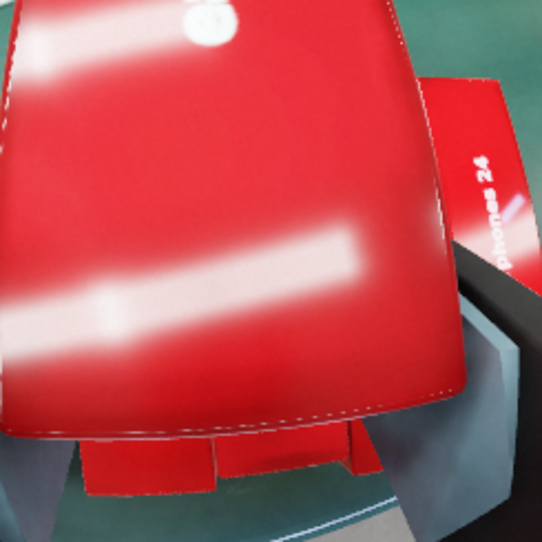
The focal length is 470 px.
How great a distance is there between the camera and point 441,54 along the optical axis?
0.239 metres

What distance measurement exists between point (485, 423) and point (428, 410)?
11 mm

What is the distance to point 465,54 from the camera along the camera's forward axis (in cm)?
24.1

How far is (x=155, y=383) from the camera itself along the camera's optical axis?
0.035 m

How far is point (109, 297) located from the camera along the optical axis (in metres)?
0.035

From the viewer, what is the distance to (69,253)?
0.114 feet

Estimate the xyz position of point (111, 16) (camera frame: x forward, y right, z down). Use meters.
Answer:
(0.037, -0.015, -0.024)

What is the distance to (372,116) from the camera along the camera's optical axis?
4.0 cm

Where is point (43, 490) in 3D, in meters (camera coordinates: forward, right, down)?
(0.044, -0.024, 0.025)

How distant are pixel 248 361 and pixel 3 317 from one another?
20 millimetres

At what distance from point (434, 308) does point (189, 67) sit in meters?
0.030

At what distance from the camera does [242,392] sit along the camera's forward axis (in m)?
0.036

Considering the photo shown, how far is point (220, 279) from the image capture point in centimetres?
3.6

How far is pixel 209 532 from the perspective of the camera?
0.621 ft

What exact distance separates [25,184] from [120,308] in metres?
0.013

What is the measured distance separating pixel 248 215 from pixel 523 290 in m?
0.028

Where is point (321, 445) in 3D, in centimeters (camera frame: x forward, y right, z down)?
(13.8, 1.6, 5.4)
